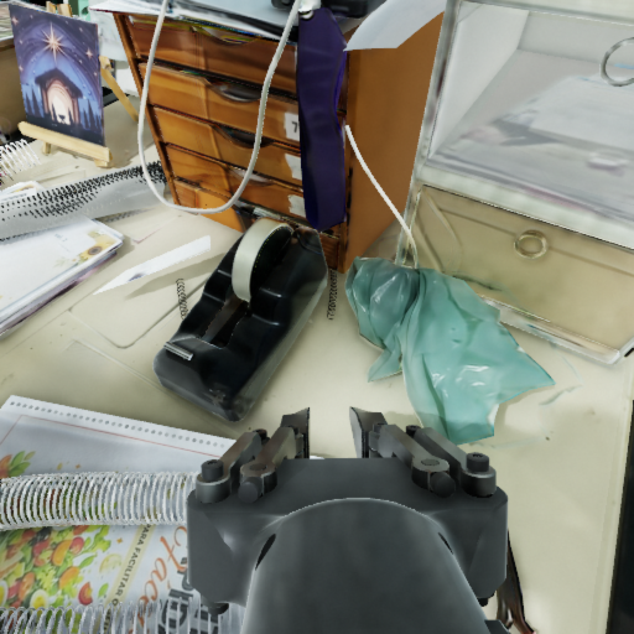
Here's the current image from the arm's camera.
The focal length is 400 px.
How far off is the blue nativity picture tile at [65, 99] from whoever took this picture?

57.5 cm, roughly.

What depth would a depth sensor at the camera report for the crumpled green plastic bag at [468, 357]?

30.6 cm.

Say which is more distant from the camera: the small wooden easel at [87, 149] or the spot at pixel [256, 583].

It's the small wooden easel at [87, 149].

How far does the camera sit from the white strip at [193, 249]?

43.7 cm, roughly.

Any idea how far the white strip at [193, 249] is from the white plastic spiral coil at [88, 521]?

Just about 26.9 cm.

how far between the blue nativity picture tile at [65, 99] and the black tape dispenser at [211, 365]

51.9 cm or so.

